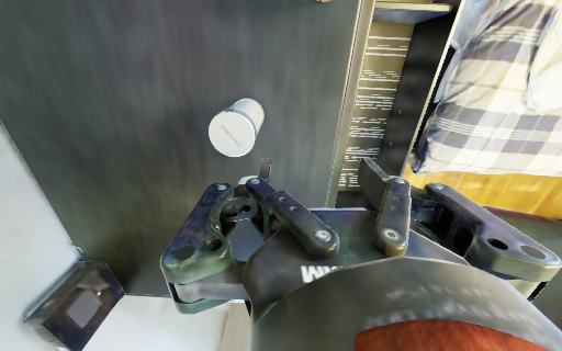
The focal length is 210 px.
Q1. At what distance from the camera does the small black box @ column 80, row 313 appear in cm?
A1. 38.5 cm

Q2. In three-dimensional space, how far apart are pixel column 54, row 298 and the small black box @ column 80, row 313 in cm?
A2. 5.2 cm

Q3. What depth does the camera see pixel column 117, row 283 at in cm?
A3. 46.0 cm

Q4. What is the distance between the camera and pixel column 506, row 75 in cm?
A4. 73.9 cm

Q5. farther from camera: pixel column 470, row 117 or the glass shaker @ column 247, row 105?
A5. Pixel column 470, row 117

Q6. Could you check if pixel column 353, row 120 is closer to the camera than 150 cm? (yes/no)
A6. Yes

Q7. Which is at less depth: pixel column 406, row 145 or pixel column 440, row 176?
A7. Pixel column 406, row 145

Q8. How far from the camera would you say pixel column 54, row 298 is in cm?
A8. 36.0 cm

